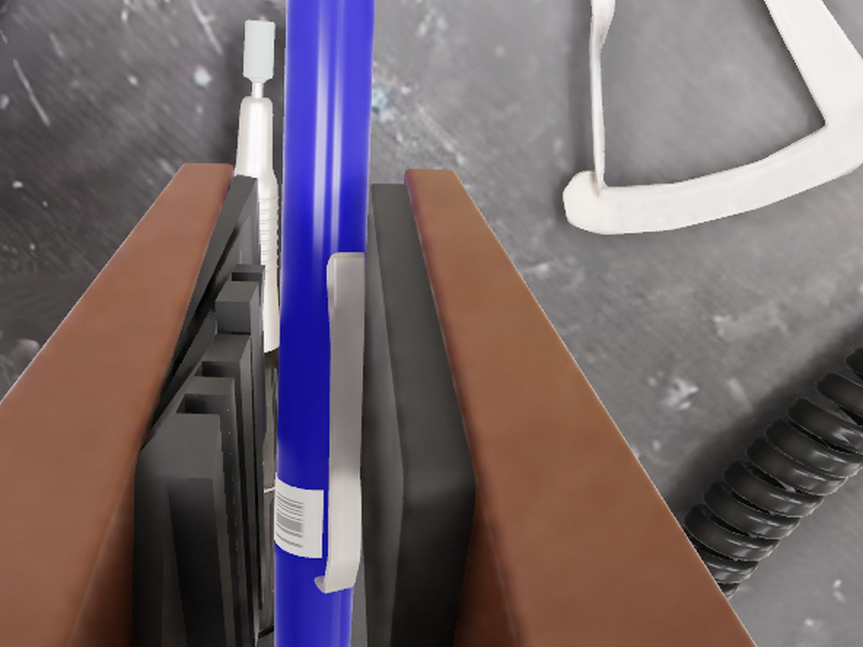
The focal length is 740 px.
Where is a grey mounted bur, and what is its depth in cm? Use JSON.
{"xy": [257, 35], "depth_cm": 15.4}
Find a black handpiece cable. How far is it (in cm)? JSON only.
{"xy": [712, 536], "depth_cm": 17.0}
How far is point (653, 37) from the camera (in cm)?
15.3
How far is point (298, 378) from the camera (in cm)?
6.7
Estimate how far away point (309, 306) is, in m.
0.066
